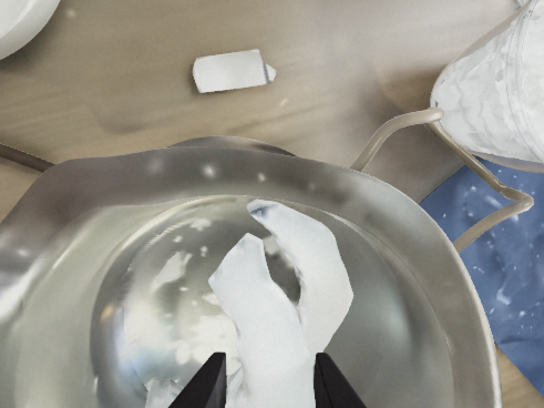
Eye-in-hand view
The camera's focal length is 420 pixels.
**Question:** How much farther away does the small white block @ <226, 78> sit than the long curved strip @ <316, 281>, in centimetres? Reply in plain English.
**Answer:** Something like 8.9 cm.

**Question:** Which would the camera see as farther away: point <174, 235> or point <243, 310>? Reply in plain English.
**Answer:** Point <174, 235> sits farther back.

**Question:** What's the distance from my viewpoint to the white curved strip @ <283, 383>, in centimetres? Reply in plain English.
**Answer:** Maybe 10.0 cm.

